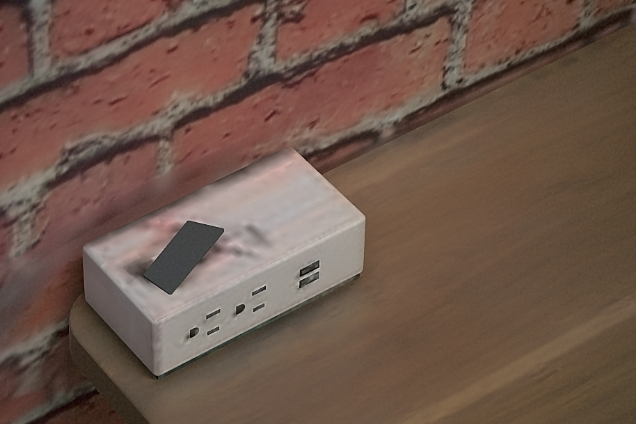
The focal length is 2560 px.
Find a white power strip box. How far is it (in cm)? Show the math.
Pixel: (179, 310)
Opposite edges: (104, 320), (346, 199)
Size in the image = √((346 − 104)² + (320 − 199)²) = 271 px
Physical size ≈ 14.7 cm
Depth = focal length × physical size / size in the image = 2560 × 14.7 / 271 = 138.9 cm
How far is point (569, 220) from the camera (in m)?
1.453
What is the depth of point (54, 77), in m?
1.295
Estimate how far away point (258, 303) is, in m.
1.368
